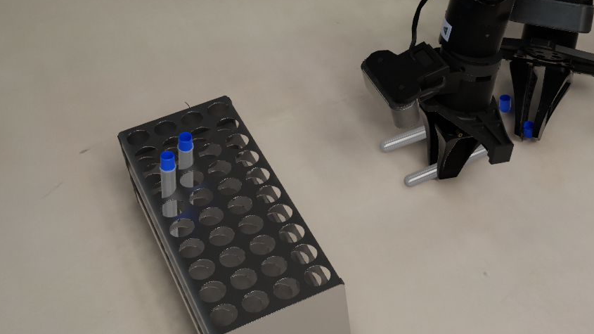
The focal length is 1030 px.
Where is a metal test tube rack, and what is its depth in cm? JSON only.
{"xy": [235, 306], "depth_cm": 79.6}
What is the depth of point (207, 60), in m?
1.189
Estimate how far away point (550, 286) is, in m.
0.905
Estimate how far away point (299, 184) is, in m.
1.021
